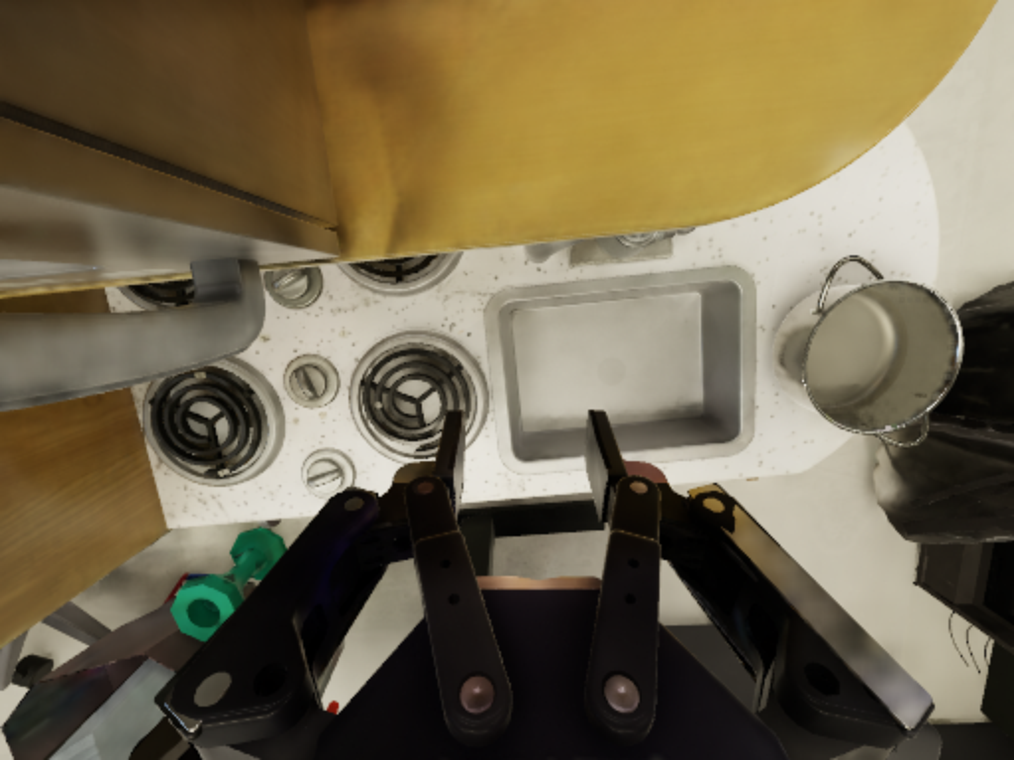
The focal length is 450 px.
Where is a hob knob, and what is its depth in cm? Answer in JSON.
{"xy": [305, 377], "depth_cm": 41.8}
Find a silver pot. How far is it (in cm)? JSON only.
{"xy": [896, 347], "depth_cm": 42.0}
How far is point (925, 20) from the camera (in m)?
0.16
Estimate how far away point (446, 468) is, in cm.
13.7
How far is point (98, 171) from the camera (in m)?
0.07
